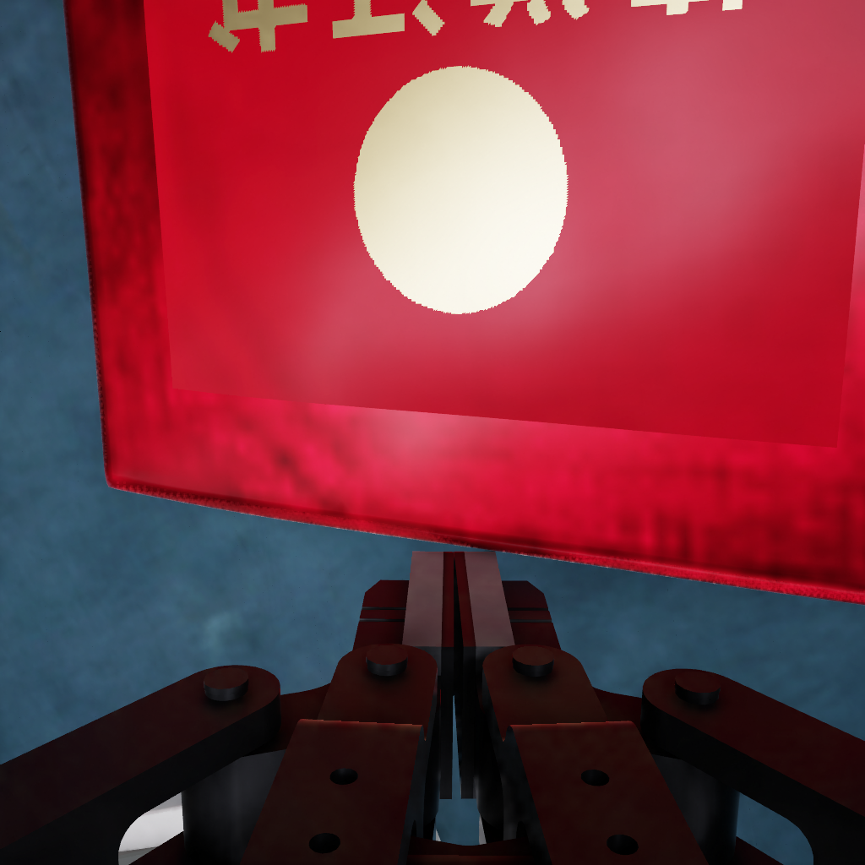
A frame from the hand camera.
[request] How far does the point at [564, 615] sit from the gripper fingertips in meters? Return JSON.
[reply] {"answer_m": 0.078}
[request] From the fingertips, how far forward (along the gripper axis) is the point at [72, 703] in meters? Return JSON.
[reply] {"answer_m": 0.100}
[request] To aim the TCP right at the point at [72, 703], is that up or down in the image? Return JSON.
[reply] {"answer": "down"}
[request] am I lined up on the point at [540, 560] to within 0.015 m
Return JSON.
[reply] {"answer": false}
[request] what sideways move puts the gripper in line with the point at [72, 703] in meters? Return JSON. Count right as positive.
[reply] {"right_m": -0.104}
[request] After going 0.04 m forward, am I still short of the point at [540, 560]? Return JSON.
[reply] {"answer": true}
